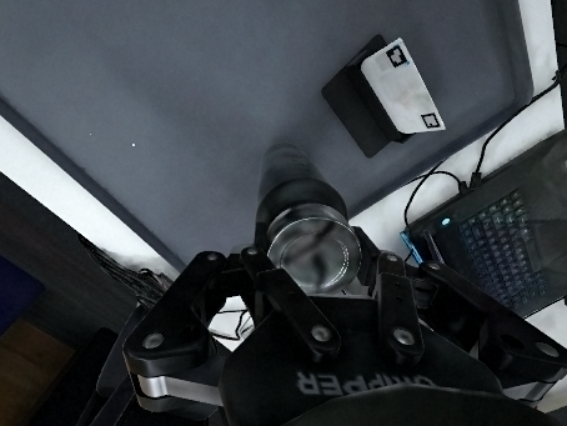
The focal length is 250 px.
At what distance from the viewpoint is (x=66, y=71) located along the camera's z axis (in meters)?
0.34

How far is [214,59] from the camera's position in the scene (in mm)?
353

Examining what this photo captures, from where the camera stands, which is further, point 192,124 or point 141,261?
point 141,261

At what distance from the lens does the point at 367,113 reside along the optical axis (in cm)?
39.7

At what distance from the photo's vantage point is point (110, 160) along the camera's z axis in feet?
1.26

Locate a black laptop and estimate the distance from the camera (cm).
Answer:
(503, 241), 49.4 cm

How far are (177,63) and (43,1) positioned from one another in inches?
6.18

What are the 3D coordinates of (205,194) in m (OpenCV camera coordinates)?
(-0.133, -0.026, 0.419)

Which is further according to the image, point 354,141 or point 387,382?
point 354,141

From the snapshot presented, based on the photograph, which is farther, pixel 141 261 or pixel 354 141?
pixel 141 261

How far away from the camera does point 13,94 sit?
0.34 metres

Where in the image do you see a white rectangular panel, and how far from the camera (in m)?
(405, 100), 0.341 m

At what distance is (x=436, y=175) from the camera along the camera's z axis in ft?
1.49

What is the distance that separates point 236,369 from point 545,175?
60.8cm

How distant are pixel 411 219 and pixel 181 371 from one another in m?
0.49

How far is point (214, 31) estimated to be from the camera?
343 millimetres

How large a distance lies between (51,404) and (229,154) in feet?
4.89

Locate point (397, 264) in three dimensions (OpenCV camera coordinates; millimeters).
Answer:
(54, 26, 121)

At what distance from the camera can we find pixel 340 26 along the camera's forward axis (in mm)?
357

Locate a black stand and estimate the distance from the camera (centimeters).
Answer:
(357,93), 38.4 centimeters
